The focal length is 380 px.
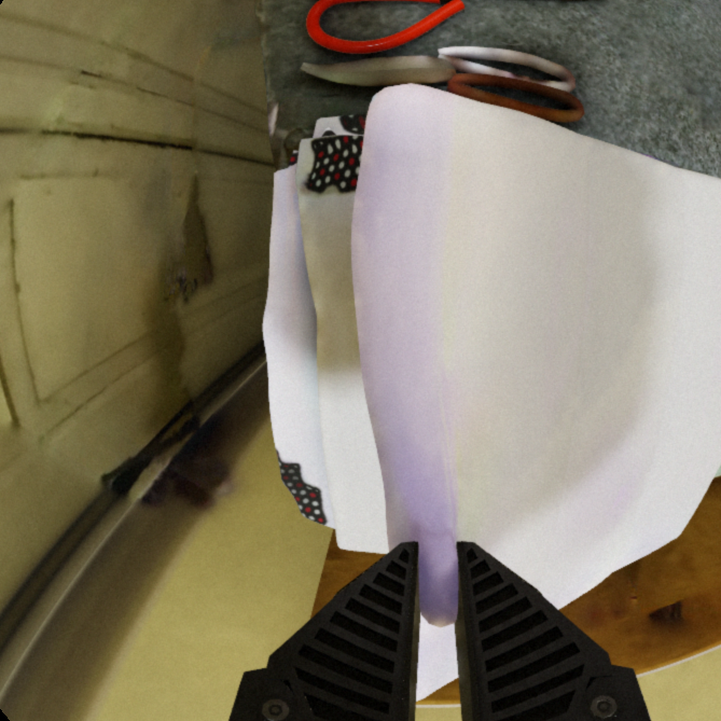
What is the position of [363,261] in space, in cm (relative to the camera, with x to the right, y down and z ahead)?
(0.0, -2.2, 8.2)

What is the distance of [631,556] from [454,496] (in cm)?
21.0

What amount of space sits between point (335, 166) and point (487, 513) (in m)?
0.19

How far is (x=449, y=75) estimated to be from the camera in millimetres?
196

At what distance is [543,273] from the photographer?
0.10 meters

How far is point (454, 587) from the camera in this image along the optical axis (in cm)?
7.4

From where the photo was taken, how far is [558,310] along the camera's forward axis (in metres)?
0.11

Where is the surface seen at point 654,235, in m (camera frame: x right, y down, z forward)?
(0.120, -0.054, 0.120)

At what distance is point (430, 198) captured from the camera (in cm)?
7.5

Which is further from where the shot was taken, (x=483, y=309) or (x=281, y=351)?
(x=281, y=351)

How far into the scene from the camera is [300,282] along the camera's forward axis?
0.23m

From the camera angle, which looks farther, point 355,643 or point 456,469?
point 456,469

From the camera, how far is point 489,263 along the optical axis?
87 mm

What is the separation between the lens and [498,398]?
10.2 cm

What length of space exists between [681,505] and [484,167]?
25.9 centimetres

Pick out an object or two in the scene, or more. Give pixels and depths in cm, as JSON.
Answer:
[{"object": "folded shirt", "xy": [530, 252], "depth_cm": 9.5}]

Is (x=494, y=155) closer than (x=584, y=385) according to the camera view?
Yes

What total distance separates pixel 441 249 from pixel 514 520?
10.1 cm
